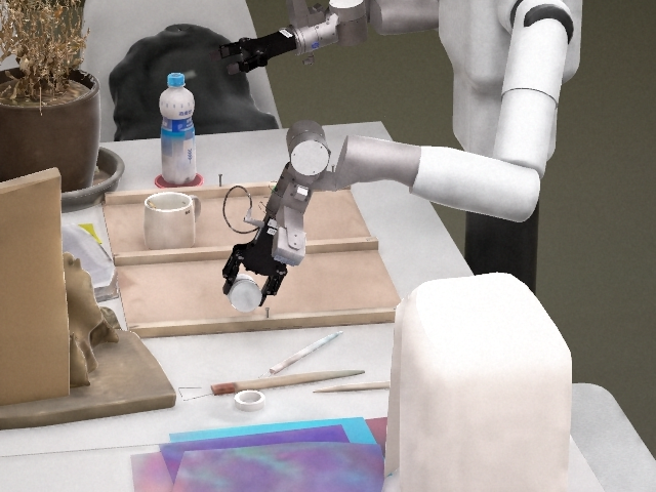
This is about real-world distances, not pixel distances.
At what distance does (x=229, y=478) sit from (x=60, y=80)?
1143 mm

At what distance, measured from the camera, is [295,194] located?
11.181 feet

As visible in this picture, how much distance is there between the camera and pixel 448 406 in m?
2.913

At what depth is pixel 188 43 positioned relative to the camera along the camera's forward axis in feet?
16.206

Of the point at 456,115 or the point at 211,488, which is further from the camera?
the point at 456,115

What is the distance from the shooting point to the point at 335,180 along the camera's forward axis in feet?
11.298

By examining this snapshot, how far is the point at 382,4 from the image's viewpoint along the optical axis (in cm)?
419.3

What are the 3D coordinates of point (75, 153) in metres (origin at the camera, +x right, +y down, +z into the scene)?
(-0.452, -0.166, 4.018)

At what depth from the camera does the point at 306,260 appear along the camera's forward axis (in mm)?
3835

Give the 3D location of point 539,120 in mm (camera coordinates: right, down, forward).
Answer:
(328, -195, 3483)

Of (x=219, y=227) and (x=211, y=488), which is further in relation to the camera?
(x=219, y=227)

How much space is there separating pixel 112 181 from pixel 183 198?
218 mm

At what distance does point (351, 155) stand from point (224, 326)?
0.376 meters

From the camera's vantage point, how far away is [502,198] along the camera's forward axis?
3.432 meters

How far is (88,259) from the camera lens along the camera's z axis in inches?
149.82

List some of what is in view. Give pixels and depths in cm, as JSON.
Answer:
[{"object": "white mug", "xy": [174, 233], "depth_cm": 384.4}, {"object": "plant pot", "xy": [49, 118], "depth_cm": 396.4}, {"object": "plastic drink bottle", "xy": [179, 149], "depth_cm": 411.1}]

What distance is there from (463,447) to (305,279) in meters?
0.882

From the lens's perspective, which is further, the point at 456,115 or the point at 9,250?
the point at 456,115
